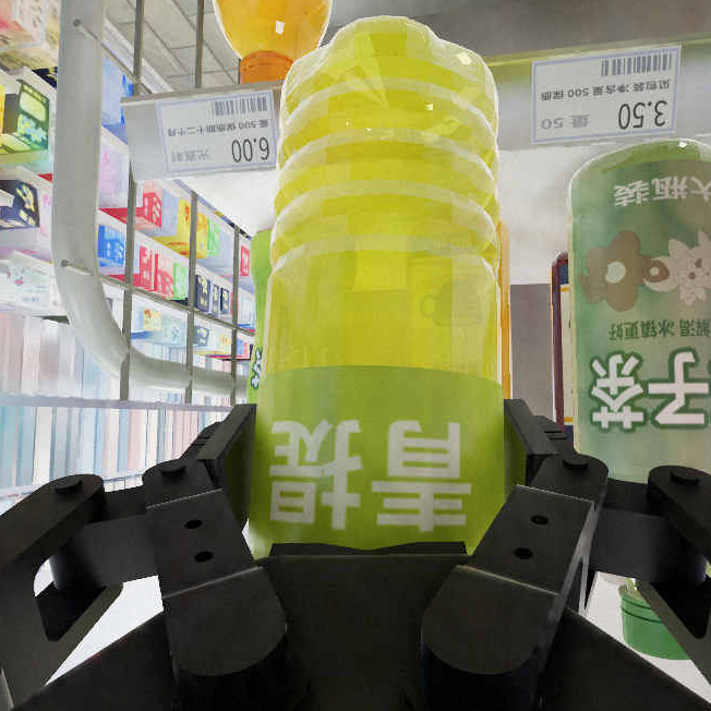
### camera to the surface at [301, 509] distance pls
(A) 6.5 inches
(B) 4.5 inches
(C) 9.4 inches
(D) 13.4 inches
B

### I want the one farther from the camera, the lime green bottle @ [341, 388] or the surface at [645, 481].
(A) the surface at [645, 481]
(B) the lime green bottle @ [341, 388]
A

### the surface at [317, 526] vs the surface at [540, 25], which is further away
(A) the surface at [317, 526]
(B) the surface at [540, 25]
B

### For this image, determine the depth of the surface at [250, 539].
(A) 2.0 inches
(B) 3.2 inches
(C) 8.2 inches
(D) 5.1 inches
D

